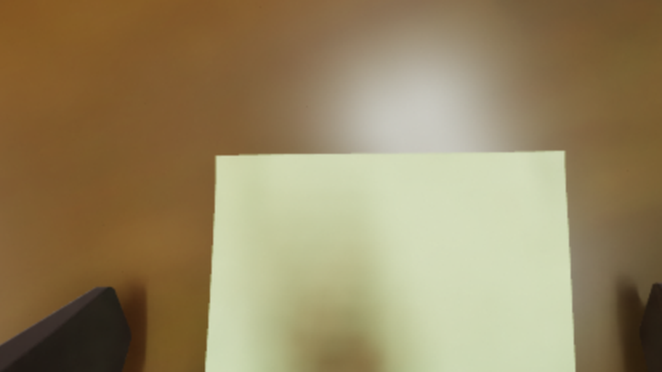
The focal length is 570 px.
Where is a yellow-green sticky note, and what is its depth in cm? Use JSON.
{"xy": [425, 308], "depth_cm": 12.0}
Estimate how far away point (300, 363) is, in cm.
11.7
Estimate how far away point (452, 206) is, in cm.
12.3
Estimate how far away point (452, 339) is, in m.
0.119
